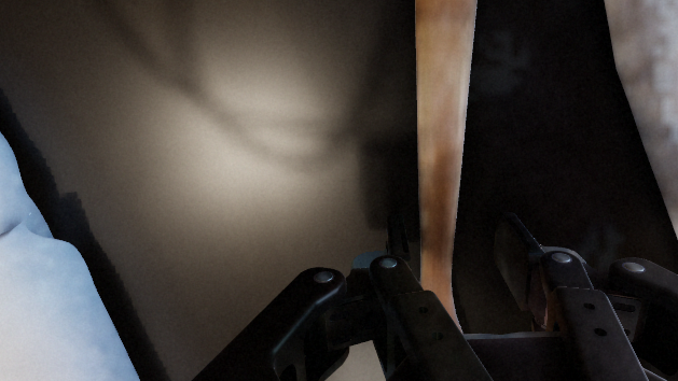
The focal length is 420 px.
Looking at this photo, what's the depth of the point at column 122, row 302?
It's roughly 20.1 centimetres from the lens.
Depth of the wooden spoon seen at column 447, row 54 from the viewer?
Its depth is about 14.3 centimetres.
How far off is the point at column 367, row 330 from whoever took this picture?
Maybe 12.0 centimetres.
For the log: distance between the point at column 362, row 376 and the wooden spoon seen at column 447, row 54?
The distance is about 15.5 centimetres.
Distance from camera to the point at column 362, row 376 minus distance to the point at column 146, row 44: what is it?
The point at column 362, row 376 is farther by 4.4 centimetres.
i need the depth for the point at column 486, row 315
The point at column 486, row 315 sits about 18.8 centimetres away.
